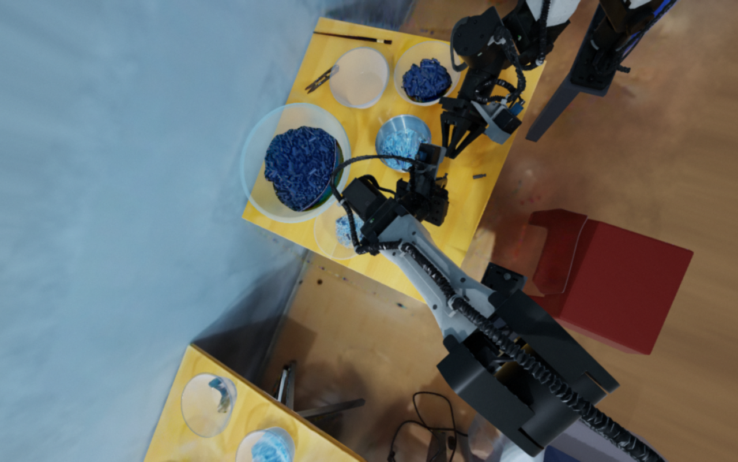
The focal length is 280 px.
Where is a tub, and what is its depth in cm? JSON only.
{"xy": [197, 394], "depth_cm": 76.4}
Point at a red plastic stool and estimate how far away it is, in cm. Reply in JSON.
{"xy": [594, 279], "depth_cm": 77.9}
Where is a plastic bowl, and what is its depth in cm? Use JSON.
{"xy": [354, 69], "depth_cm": 72.7}
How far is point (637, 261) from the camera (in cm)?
75.8
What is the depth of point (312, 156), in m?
0.692
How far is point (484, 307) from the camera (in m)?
0.233
